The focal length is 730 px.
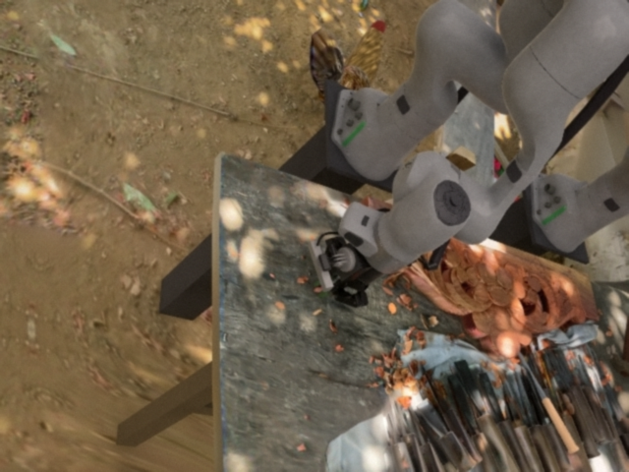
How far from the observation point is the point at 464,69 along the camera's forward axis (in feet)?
4.253

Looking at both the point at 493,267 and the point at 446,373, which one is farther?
the point at 493,267

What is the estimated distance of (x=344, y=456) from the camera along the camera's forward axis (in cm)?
120.6

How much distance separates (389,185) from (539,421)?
1.905 ft

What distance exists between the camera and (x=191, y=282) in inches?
81.65

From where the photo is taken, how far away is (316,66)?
8.709 ft

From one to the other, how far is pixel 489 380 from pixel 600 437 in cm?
29.1

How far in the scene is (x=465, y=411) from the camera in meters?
1.388

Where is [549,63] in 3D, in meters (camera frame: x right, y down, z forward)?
(0.319, -0.234, 0.990)

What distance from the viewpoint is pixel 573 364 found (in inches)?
64.77

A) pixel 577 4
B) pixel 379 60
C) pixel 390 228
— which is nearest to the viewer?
pixel 577 4

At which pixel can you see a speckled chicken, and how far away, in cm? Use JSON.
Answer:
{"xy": [356, 75], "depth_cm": 286.7}

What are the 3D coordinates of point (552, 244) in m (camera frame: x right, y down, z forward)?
(0.593, 0.021, 1.821)

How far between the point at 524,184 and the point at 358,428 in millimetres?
492

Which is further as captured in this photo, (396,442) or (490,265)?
(490,265)

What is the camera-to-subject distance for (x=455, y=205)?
1063 millimetres

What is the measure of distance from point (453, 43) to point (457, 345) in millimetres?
594

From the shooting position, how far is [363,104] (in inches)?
59.84
